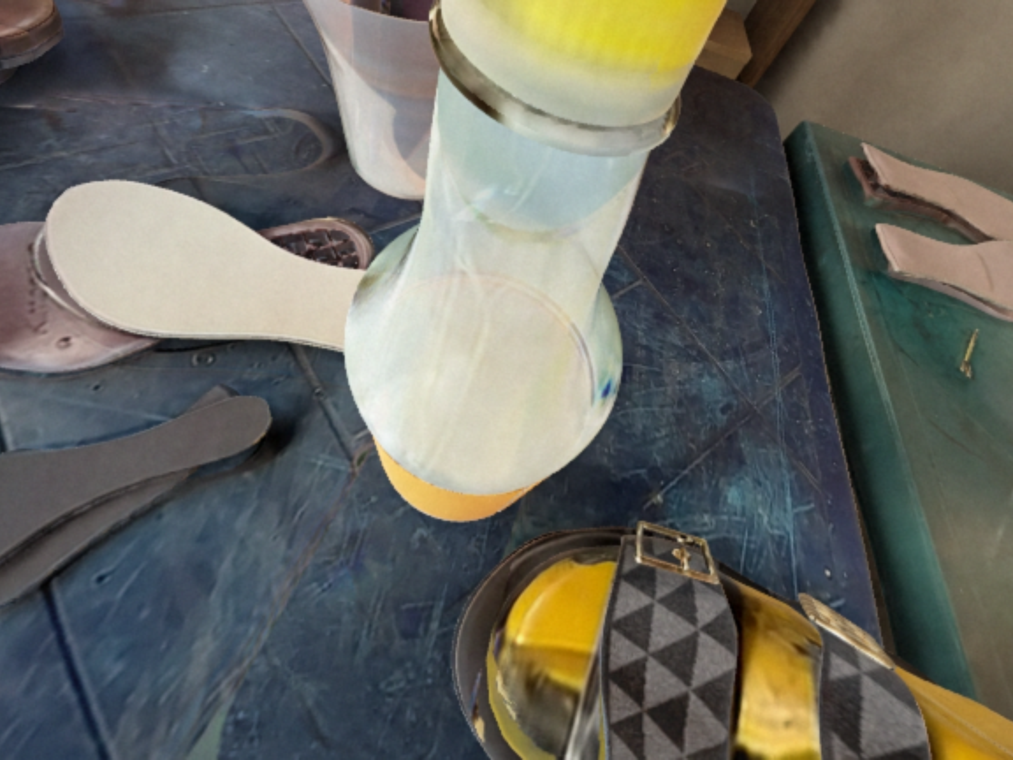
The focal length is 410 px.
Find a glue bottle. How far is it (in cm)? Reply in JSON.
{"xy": [438, 322], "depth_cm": 8.9}
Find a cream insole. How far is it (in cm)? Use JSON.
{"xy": [145, 231], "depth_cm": 23.6}
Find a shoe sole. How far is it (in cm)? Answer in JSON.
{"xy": [29, 317], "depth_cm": 21.3}
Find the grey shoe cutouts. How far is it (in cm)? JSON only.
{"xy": [64, 477], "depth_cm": 18.9}
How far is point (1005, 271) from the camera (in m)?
0.44
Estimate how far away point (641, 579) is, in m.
0.17
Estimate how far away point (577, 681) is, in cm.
15.4
